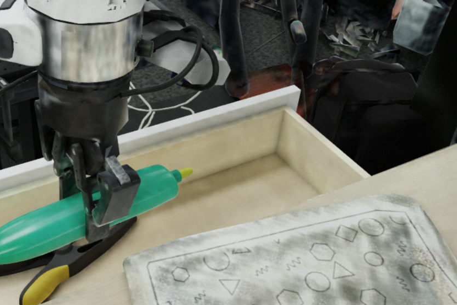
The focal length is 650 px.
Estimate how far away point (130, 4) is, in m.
0.443
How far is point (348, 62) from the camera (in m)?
2.155
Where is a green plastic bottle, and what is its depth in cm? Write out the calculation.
Location: (38, 232)
Edge pixels: (28, 212), (44, 254)
Size in pixels = sqrt((44 - 28)^2 + (254 - 212)^2) = 45 px
Actual size ≈ 4.2 cm
Distance = focal length * actual size / size in pixels = 650 * 4.2 / 45 = 60.7 cm
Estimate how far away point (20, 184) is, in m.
0.840
